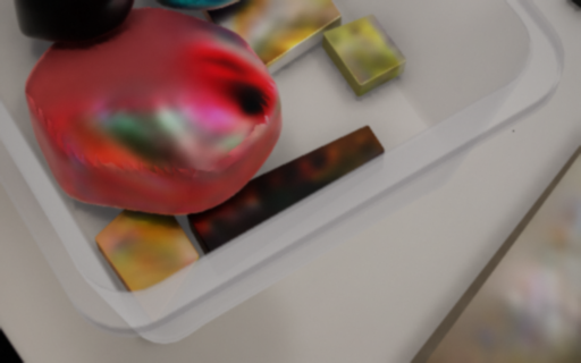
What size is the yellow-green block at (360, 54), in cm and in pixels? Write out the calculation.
Real size ≈ 3.2 cm
Edges: (340, 26), (381, 84)
Size in the image = √((381 − 340)² + (84 − 26)²) = 71 px
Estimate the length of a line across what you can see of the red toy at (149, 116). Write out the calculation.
Real size ≈ 10.1 cm
Edges: (47, 162), (265, 66)
Size in the image = √((265 − 47)² + (162 − 66)²) = 238 px
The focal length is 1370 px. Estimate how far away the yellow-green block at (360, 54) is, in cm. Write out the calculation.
Depth = focal length × real size / size in the image = 1370 × 3.2 / 71 = 61.7 cm
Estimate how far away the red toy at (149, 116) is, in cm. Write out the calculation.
Depth = focal length × real size / size in the image = 1370 × 10.1 / 238 = 58.1 cm
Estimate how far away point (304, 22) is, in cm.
61.1
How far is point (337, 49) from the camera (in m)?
0.60
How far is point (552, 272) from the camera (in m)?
0.50
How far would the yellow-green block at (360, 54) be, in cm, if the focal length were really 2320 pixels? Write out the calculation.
Depth = focal length × real size / size in the image = 2320 × 3.2 / 71 = 104.6 cm
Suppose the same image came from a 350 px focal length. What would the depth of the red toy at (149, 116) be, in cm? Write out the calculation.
Depth = focal length × real size / size in the image = 350 × 10.1 / 238 = 14.9 cm
